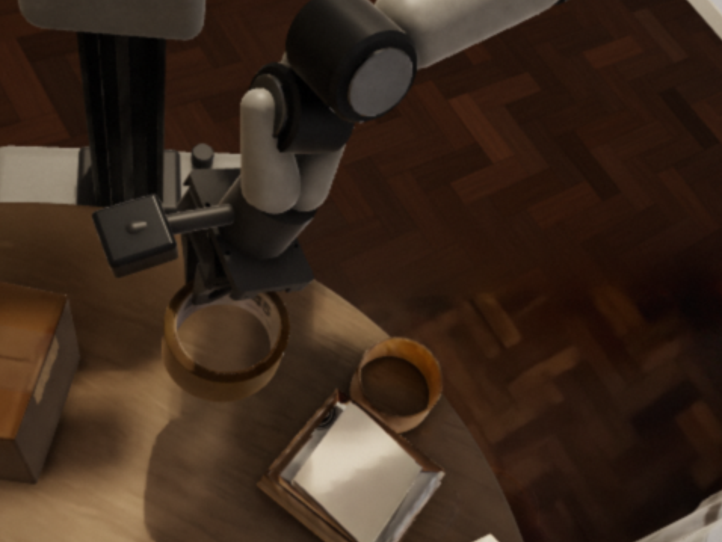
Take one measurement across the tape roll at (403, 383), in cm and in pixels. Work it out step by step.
Real span ≈ 8.4 cm
Opposite edges: (364, 354), (433, 406)
Apparent span = √((433 − 364)² + (406 − 354)²) = 86 px
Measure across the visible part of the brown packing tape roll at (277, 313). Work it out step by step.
Real span ≈ 8.9 cm
Opposite edges: (163, 334), (283, 352)
Apparent span = √((283 − 163)² + (352 − 334)²) = 121 px
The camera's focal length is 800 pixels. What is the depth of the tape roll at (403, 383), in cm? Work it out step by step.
Depth = focal length × real span / apparent span = 800 × 8.4 / 86 = 78.1 cm
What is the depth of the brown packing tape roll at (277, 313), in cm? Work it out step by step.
Depth = focal length × real span / apparent span = 800 × 8.9 / 121 = 58.8 cm
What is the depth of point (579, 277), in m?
1.868
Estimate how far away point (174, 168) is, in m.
1.348
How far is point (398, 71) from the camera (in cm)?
47.3
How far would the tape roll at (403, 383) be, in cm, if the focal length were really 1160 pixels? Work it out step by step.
Depth = focal length × real span / apparent span = 1160 × 8.4 / 86 = 113.3 cm
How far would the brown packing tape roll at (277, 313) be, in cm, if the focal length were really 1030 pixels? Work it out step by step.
Depth = focal length × real span / apparent span = 1030 × 8.9 / 121 = 75.8 cm
